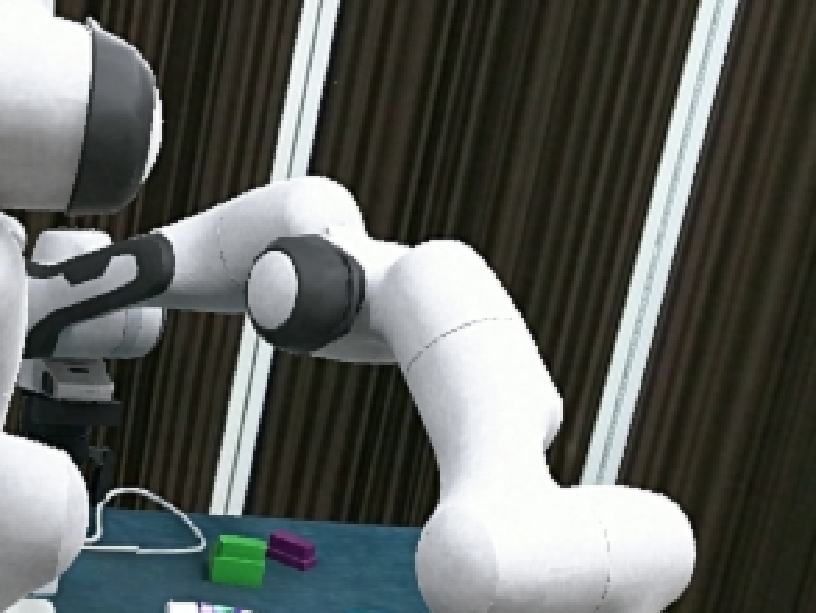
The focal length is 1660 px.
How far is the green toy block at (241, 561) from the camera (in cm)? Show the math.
Physical size: about 6.5 cm
Edge pixels: (209, 557), (263, 564)
Size in the image = sqrt((263 - 209)^2 + (564 - 557)^2) = 54 px
Depth = focal length * physical size / size in the image = 1660 * 6.5 / 54 = 199.8 cm
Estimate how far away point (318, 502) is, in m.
2.587
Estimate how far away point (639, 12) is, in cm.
237.1
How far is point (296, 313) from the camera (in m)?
1.394
